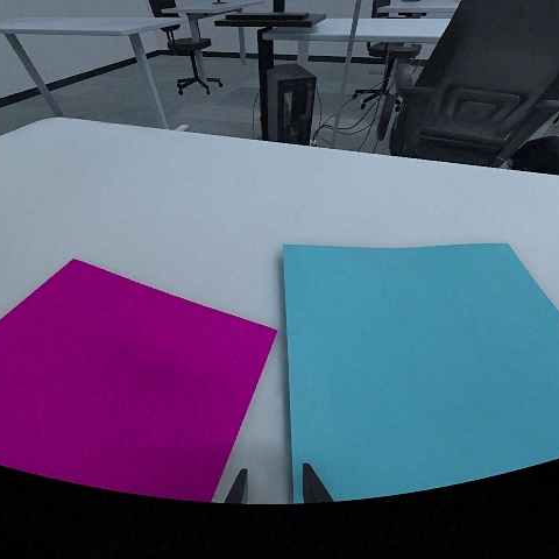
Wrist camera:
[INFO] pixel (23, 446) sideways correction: 148 millimeters left.
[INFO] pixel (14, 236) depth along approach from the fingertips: 162 millimeters.
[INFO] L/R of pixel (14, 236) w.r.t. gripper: Left.
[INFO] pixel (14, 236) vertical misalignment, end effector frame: 123 millimeters up.
